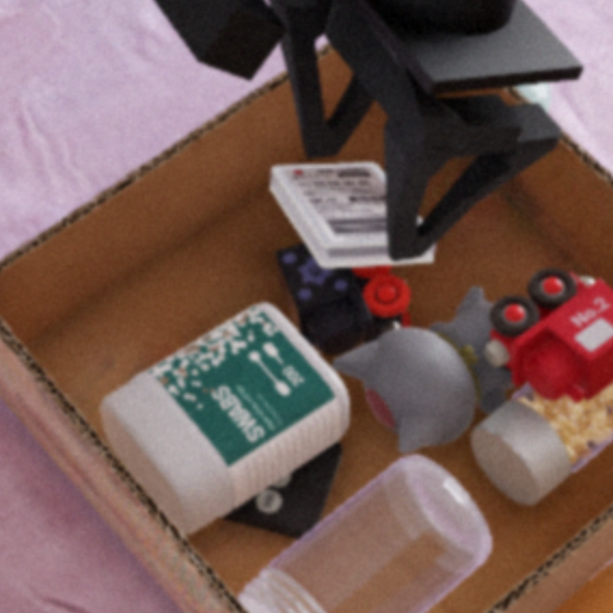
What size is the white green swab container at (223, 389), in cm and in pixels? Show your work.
Physical size ≈ 6.6 cm
Opposite edges: (212, 330), (301, 464)
Size in the image = √((301 − 212)² + (464 − 330)²) = 161 px
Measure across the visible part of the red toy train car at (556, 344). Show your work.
Physical size ≈ 5.2 cm
Opposite edges: (526, 381), (607, 284)
Size in the image = √((607 − 526)² + (381 − 284)²) = 126 px
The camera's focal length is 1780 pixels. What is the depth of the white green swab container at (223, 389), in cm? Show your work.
Distance from the camera = focal length × physical size ÷ size in the image = 1780 × 6.6 ÷ 161 = 73.0 cm
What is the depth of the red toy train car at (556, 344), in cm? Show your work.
Distance from the camera = focal length × physical size ÷ size in the image = 1780 × 5.2 ÷ 126 = 73.5 cm
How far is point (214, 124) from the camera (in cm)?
76.5
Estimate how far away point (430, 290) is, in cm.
80.5
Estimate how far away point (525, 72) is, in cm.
61.5
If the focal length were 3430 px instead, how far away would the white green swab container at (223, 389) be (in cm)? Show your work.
Distance from the camera = focal length × physical size ÷ size in the image = 3430 × 6.6 ÷ 161 = 140.6 cm
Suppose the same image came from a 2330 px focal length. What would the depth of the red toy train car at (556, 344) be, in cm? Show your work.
Distance from the camera = focal length × physical size ÷ size in the image = 2330 × 5.2 ÷ 126 = 96.2 cm
